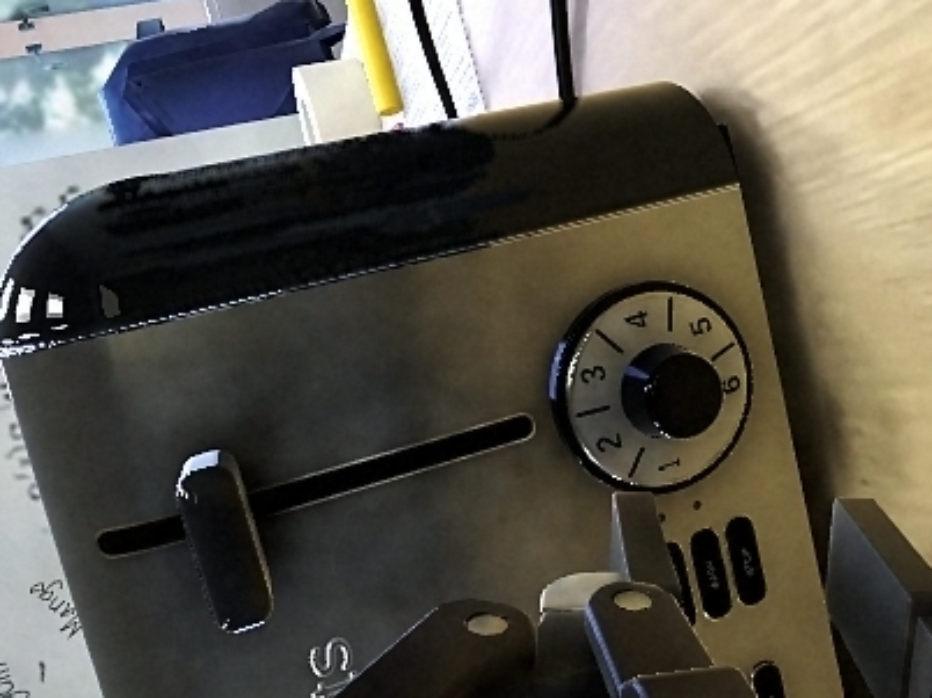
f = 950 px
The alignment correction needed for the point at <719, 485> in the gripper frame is 8 millimetres right and 16 millimetres down.
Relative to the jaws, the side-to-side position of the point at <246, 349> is 98 millimetres left.
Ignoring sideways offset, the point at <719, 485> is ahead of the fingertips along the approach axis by 68 millimetres.
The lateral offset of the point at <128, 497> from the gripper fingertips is 121 millimetres left.
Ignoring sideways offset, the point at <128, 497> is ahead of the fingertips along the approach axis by 32 millimetres.
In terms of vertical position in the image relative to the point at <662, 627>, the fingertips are further up.
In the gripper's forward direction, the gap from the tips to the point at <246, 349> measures 42 millimetres.
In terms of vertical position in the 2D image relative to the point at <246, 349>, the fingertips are further down.
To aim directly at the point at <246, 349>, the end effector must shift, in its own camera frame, up.
